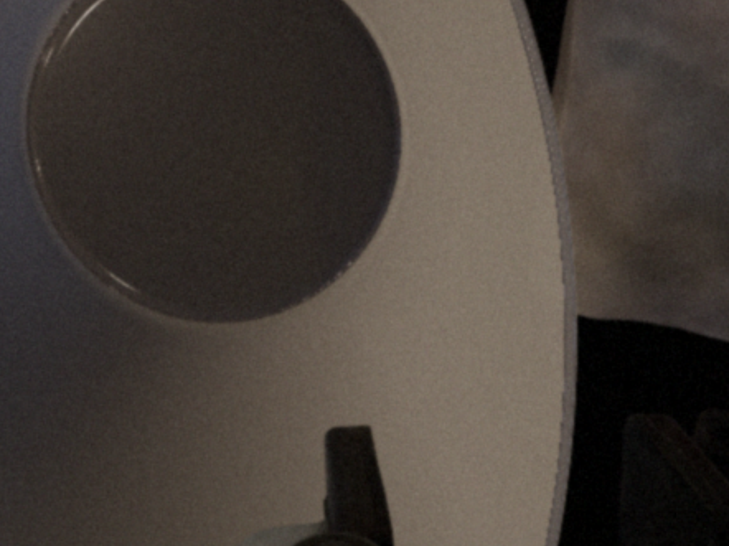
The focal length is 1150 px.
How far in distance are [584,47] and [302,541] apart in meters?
0.34

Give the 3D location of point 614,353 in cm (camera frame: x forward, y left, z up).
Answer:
(49.1, -10.5, -3.4)

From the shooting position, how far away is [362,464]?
0.15 meters

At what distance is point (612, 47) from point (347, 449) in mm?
314

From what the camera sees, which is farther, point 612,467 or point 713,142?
point 612,467

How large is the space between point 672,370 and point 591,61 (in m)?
0.14

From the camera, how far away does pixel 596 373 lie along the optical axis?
1.619 ft

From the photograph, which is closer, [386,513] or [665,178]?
[386,513]

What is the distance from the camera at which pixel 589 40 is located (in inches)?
17.23

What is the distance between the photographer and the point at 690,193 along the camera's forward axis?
44.3cm

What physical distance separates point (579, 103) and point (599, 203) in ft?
0.13

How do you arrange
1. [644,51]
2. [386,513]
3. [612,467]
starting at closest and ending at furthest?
1. [386,513]
2. [644,51]
3. [612,467]

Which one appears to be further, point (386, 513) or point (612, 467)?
point (612, 467)

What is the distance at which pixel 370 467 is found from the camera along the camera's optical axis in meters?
0.15

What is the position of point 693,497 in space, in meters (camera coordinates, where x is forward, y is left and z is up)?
(0.143, -0.040, -0.028)

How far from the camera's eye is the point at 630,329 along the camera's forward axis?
488 mm

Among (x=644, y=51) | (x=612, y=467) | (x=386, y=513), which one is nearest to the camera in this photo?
(x=386, y=513)

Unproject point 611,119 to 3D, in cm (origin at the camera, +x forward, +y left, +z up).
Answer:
(44.0, -9.2, 5.7)

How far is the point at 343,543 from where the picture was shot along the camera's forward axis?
4.89 inches

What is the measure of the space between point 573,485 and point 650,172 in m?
0.15

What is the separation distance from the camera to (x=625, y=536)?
0.17 meters

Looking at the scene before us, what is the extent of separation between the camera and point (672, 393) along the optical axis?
0.49m

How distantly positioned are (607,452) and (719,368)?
2.32 inches
